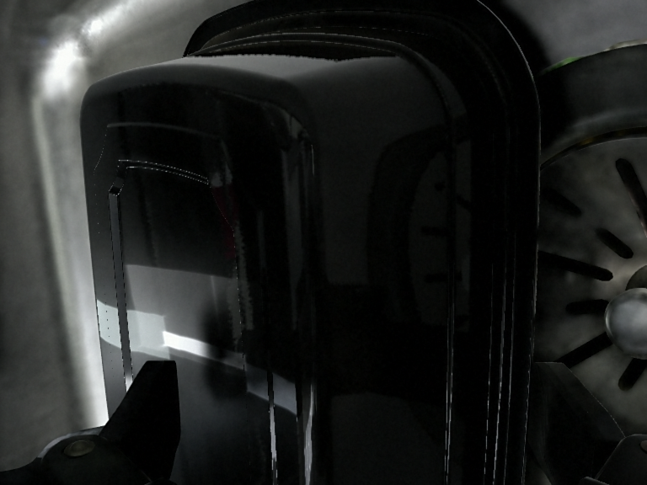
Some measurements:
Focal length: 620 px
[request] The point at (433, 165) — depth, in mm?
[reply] 132 mm.
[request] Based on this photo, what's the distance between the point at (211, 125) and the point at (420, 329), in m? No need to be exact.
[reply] 0.06 m.
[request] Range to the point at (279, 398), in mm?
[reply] 135 mm.
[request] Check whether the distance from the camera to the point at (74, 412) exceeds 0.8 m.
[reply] No.
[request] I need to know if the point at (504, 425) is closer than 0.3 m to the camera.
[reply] Yes.
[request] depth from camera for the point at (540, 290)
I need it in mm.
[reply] 163 mm.
